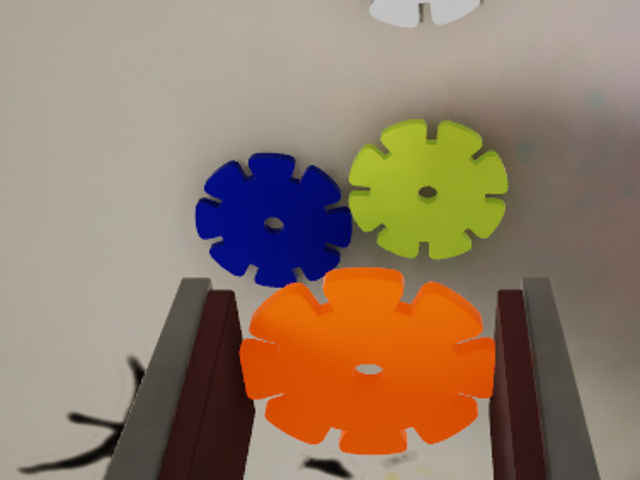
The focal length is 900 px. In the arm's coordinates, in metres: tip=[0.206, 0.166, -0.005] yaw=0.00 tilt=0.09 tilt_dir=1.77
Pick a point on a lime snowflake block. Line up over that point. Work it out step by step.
Lime snowflake block: pixel (419, 213)
Spot straight below the gripper: (393, 101)
Gap right in the image ≈ 0.006 m
Gap up in the image ≈ -0.024 m
Image right, in the arm's axes = (cos(yaw), sin(yaw)) = (cos(0.00), sin(0.00)) = (1.000, 0.000)
Image up, in the arm's axes = (-sin(yaw), cos(yaw)) = (0.000, 1.000)
Move = gap right × image right + gap up × image up = 0.006 × (1.000, 0.000) + (-0.024) × (0.000, 1.000) = (0.006, -0.024) m
Target = tip + move = (0.206, 0.166) + (0.006, -0.024) = (0.212, 0.142) m
Length of the move = √(0.006² + (-0.024)²) = 0.025 m
Lined up before moving (within 0.02 m)? 0.025 ≥ 0.02, so no
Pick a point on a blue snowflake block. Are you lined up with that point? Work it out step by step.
Blue snowflake block: pixel (286, 249)
Spot straight below the gripper: (393, 101)
Gap right in the image ≈ -0.023 m
Gap up in the image ≈ -0.034 m
Image right, in the arm's axes = (cos(yaw), sin(yaw)) = (cos(0.00), sin(0.00)) = (1.000, 0.000)
Image up, in the arm's axes = (-sin(yaw), cos(yaw)) = (0.000, 1.000)
Move = gap right × image right + gap up × image up = -0.023 × (1.000, 0.000) + (-0.034) × (0.000, 1.000) = (-0.023, -0.034) m
Target = tip + move = (0.206, 0.166) + (-0.023, -0.034) = (0.183, 0.132) m
Length of the move = √((-0.023)² + (-0.034)²) = 0.041 m
Lined up (within 0.02 m)? 0.041 ≥ 0.02, so no
